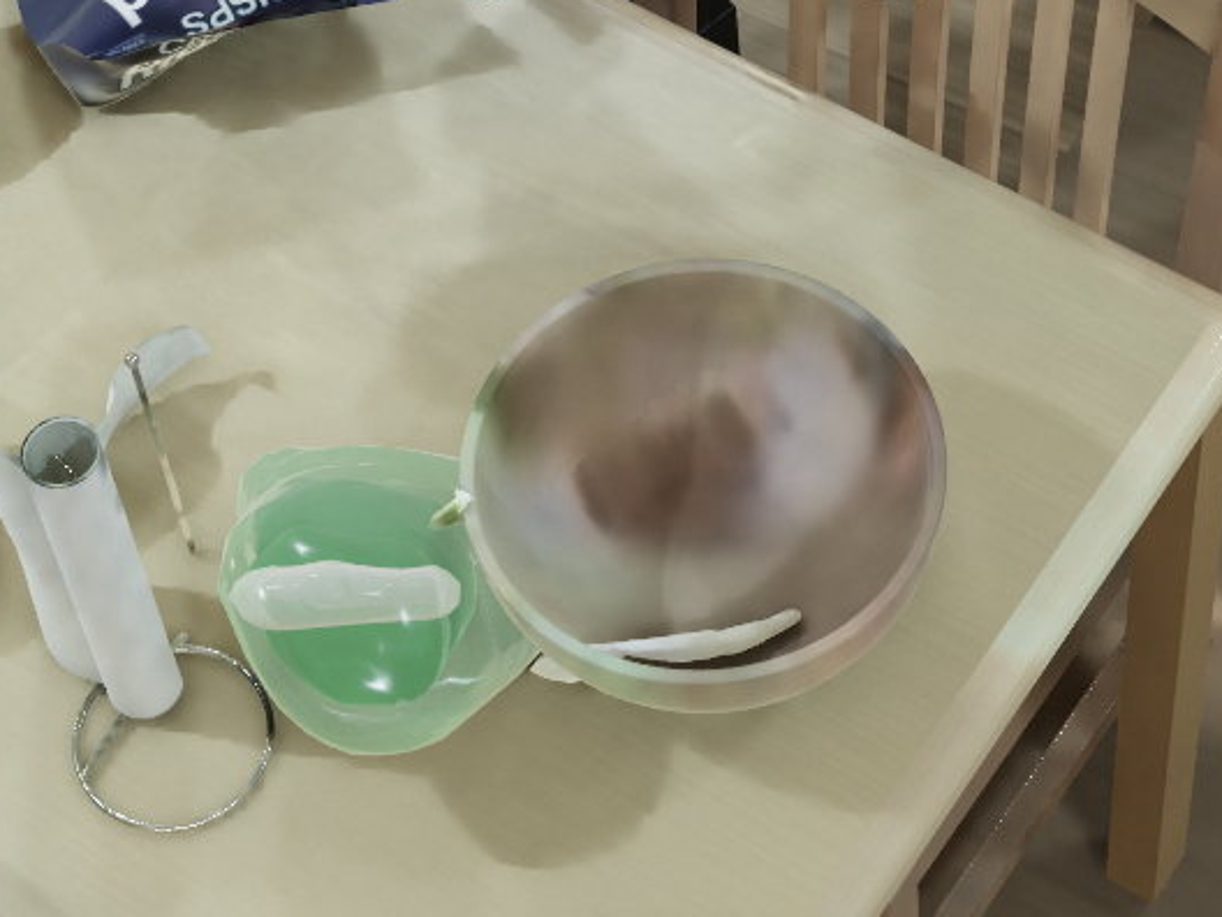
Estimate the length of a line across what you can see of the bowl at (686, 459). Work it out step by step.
Real size ~ 27.5 cm
Edge pixels: (460, 486), (946, 486)
Size in pixels = 946 - 460 = 486 px
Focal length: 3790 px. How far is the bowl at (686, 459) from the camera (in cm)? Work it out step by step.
Depth = focal length * real size / size in pixels = 3790 * 27.5 / 486 = 214.5 cm
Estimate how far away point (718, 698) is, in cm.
209.1
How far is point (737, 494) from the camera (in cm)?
227.2
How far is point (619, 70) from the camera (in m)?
2.469
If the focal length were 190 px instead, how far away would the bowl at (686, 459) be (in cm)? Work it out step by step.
Depth = focal length * real size / size in pixels = 190 * 27.5 / 486 = 10.8 cm
